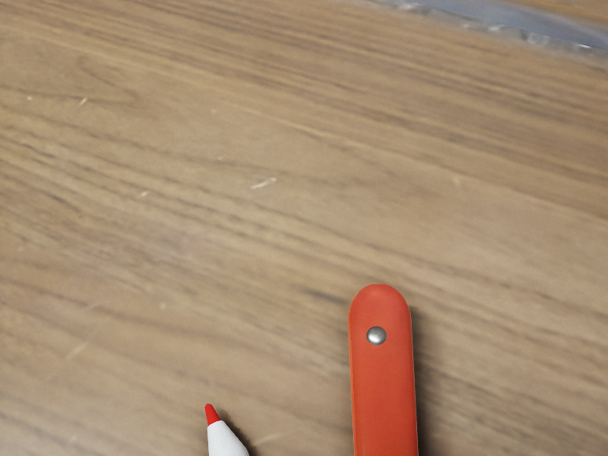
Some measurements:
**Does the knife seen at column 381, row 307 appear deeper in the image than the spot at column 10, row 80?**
No

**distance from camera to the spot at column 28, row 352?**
About 233 millimetres

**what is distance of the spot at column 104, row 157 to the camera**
About 269 millimetres

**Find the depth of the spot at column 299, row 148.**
About 263 millimetres

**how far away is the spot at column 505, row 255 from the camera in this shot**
About 235 millimetres

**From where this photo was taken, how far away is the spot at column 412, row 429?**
About 190 millimetres

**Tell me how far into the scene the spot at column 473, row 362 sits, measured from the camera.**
About 218 millimetres

